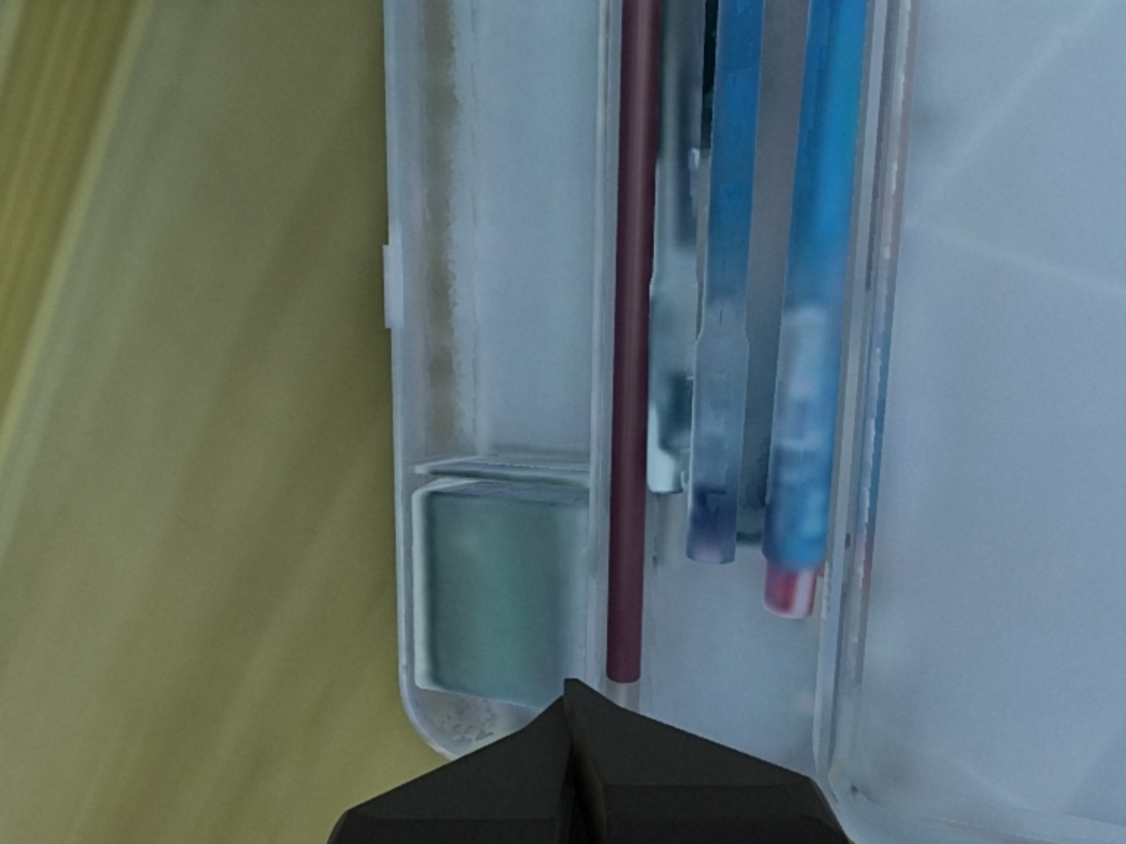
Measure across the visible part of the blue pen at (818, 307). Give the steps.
Real size: about 1.0 cm
Opposite edges: (783, 305), (844, 310)
Size in the image = sqrt((844 - 783)^2 + (310 - 305)^2) = 61 px
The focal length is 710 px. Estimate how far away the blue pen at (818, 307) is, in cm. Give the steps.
Depth = focal length * real size / size in the image = 710 * 1.0 / 61 = 11.6 cm
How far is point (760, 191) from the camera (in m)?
0.134
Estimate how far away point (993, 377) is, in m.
0.122
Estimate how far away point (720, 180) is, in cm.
12.8
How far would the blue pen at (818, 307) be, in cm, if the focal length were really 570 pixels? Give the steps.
Depth = focal length * real size / size in the image = 570 * 1.0 / 61 = 9.3 cm
